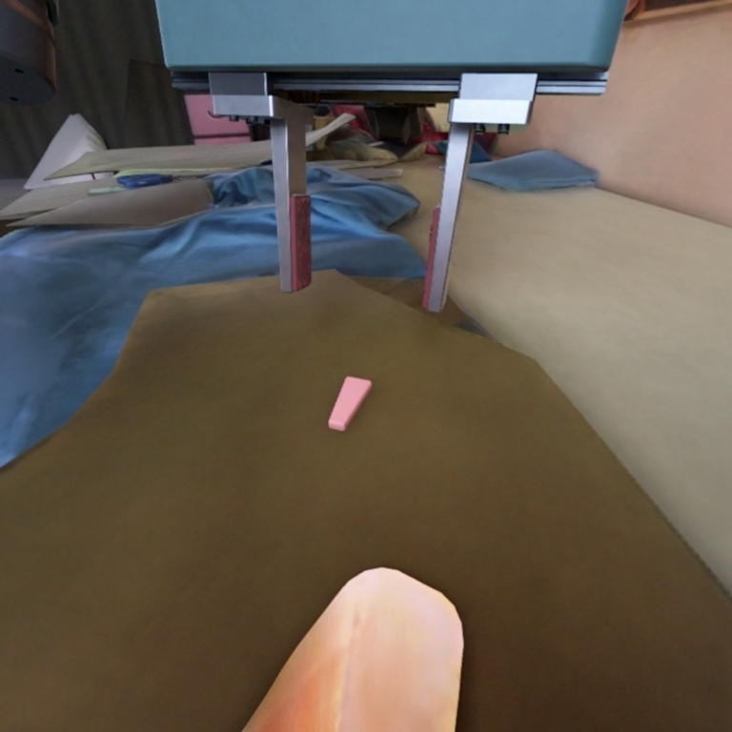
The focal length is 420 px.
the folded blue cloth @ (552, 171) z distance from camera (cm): 75.1
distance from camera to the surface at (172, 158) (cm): 102.4
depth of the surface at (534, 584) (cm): 13.8
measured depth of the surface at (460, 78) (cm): 12.9
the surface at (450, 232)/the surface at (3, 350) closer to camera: surface at (450, 232)
